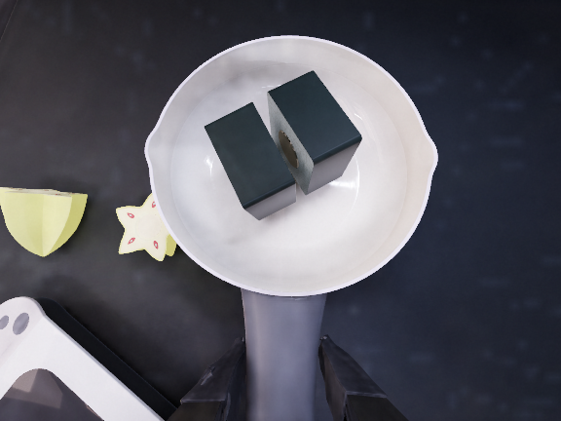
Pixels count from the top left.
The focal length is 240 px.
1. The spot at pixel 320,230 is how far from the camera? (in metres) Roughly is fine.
0.12
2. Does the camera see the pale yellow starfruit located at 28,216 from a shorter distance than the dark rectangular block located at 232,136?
no
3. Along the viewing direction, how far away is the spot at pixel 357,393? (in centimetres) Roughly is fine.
7
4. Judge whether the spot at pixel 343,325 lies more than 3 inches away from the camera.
yes
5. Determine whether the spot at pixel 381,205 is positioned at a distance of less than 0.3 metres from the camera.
yes
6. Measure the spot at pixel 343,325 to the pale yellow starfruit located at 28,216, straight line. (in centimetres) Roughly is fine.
23
